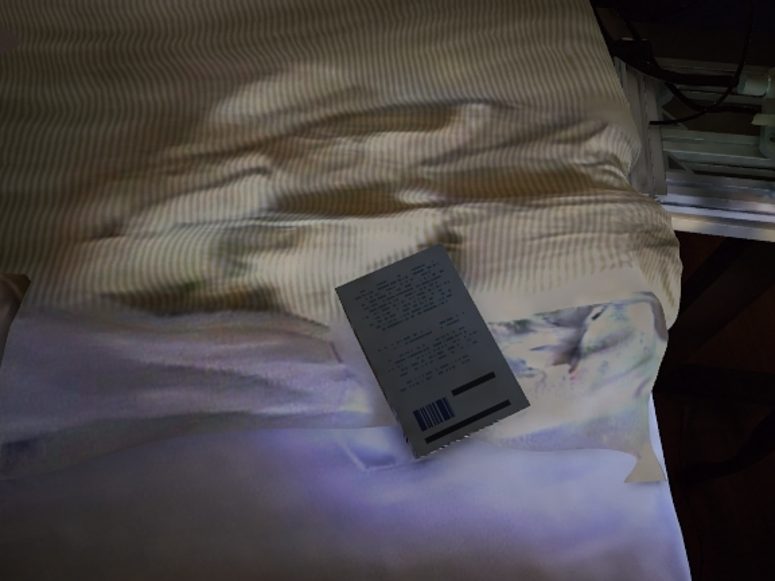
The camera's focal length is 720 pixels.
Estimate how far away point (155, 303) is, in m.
0.77
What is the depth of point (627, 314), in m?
0.73
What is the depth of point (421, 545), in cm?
68.5
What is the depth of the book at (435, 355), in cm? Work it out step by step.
Real size ≈ 19.5 cm
Endpoints: (391, 263), (472, 432)
Apparent size = √((472 - 391)² + (432 - 263)²) = 187 px
Depth = focal length · real size / apparent size = 720 · 19.5 / 187 = 75.1 cm
